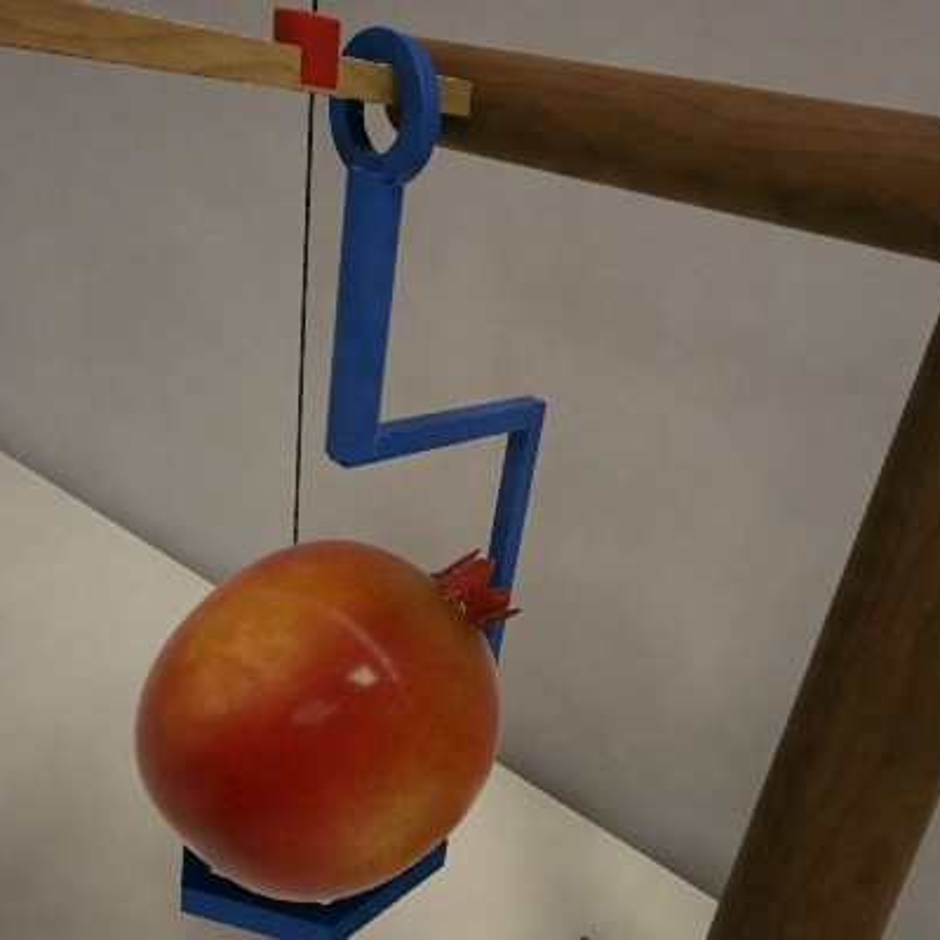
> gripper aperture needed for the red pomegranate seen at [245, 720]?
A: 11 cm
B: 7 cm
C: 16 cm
B: 7 cm
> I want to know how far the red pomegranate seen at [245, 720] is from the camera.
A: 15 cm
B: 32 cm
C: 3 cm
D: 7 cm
A: 15 cm
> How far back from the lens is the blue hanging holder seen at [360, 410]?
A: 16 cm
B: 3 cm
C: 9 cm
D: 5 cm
A: 16 cm
